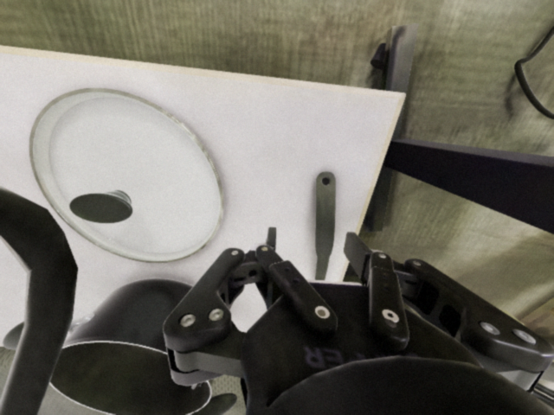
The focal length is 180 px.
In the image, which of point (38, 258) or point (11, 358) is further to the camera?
point (11, 358)

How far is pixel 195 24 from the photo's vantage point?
20.01 inches

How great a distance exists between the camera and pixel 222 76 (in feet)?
0.64

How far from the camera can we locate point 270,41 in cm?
52.4

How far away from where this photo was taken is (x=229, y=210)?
264mm

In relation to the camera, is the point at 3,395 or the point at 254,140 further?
the point at 254,140

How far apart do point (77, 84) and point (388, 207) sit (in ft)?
2.93

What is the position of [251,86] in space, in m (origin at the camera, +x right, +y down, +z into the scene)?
(-0.028, -0.135, 0.200)

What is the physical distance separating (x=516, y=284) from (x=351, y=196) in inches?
55.64

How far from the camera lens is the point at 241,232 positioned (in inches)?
11.03

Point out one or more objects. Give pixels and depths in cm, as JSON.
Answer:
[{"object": "clear glass pot lid", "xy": [107, 184], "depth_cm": 20.9}, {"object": "black spoon", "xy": [324, 208], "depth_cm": 24.1}]

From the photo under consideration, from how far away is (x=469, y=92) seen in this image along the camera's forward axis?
581 mm

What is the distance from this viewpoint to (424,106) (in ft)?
1.96

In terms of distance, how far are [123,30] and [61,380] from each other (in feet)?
2.65

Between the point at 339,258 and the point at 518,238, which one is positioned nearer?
the point at 339,258

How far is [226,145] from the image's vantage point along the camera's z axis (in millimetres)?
226

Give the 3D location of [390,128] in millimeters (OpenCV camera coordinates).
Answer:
(139, -97, 219)

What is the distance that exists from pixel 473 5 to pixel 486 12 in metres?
0.04
